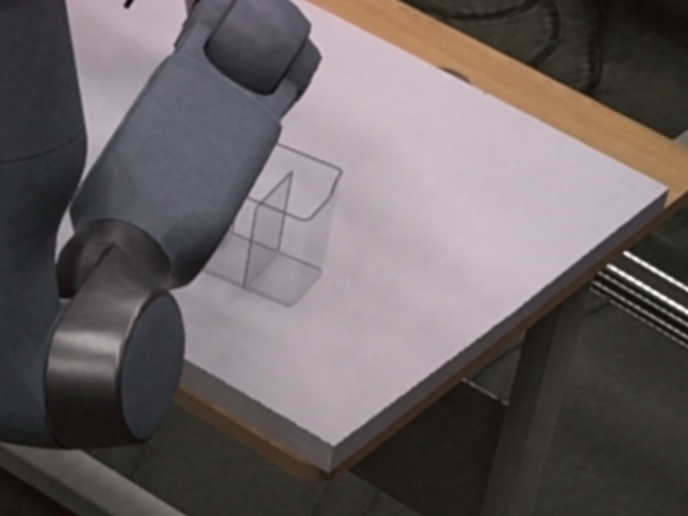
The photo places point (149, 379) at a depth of 157 cm.
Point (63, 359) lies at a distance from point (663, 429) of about 163 cm.
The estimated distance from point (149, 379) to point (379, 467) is 100 cm.
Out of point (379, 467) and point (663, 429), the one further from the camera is point (663, 429).
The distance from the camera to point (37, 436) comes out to 157 cm.
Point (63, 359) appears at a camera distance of 154 cm.
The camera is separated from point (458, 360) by 201 cm.
